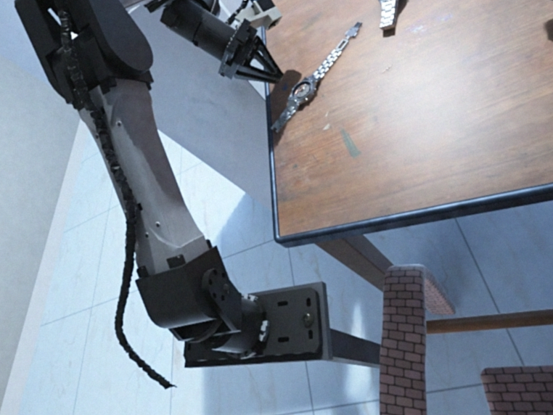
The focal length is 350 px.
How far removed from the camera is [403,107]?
48.7cm

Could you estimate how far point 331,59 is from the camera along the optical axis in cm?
59.4

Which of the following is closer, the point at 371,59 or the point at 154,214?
the point at 154,214

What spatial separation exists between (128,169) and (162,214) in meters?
0.056

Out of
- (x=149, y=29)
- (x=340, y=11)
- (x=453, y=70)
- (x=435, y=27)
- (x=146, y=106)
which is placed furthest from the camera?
(x=149, y=29)

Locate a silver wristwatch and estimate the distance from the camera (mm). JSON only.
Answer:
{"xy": [299, 94], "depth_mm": 593}

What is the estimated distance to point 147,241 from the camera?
0.354 metres

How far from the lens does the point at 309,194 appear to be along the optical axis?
0.513 metres

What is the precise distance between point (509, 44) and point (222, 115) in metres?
0.645

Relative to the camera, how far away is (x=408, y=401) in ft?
1.890

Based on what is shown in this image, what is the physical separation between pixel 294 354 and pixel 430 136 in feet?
1.042

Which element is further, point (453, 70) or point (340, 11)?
point (340, 11)

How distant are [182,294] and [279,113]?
1.246ft

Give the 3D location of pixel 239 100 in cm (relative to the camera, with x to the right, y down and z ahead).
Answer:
(-9.5, -27.1, 86.7)

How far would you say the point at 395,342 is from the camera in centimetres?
61.5

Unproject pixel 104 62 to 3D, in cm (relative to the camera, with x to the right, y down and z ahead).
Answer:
(-16.3, -13.8, 32.1)

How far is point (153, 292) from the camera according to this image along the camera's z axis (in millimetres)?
360

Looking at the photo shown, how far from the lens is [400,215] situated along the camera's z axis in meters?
0.428
